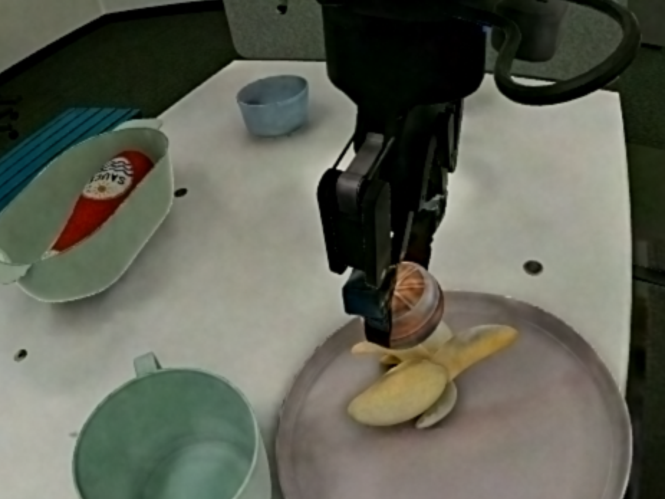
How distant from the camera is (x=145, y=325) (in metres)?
0.485

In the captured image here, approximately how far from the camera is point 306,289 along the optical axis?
0.501m

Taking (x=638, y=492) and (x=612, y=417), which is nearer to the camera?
(x=612, y=417)

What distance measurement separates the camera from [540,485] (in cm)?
32.0

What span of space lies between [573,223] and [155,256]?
47.2 cm

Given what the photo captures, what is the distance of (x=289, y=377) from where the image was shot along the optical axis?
424 millimetres

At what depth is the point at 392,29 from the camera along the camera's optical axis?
18.7 centimetres

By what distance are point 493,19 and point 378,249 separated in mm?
107

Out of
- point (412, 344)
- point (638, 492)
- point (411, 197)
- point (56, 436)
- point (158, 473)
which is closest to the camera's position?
point (411, 197)

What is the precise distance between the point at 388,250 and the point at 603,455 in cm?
25.1

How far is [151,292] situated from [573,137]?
58.3 cm

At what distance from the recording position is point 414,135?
0.763ft

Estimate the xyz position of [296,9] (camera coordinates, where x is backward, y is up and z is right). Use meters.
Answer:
(-0.907, 0.456, -0.060)

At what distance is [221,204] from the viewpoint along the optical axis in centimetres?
62.8

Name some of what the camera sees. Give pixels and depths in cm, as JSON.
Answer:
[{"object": "peeled banana", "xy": [431, 376], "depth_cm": 35.9}, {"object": "blue-grey container", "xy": [279, 111], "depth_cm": 70.8}, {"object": "green cup", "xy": [213, 486], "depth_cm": 34.7}, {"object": "green colander", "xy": [32, 212], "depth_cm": 55.1}]

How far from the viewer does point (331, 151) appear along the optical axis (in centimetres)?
69.3

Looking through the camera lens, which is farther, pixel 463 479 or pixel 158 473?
pixel 158 473

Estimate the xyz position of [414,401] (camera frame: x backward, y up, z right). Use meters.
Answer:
(-0.350, -0.106, 0.059)
